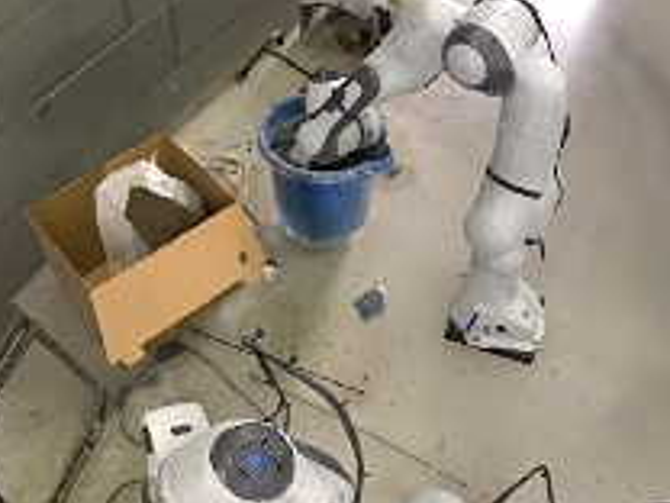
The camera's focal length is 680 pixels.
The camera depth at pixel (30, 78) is 1.3 m.
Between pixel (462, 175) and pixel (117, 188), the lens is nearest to pixel (117, 188).
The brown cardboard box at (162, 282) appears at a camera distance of 1.2 m.
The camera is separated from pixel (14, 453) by 1.2 m.
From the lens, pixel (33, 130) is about 1.3 m away.
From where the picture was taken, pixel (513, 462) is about 1.3 m away.
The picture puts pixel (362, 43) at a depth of 2.2 m.
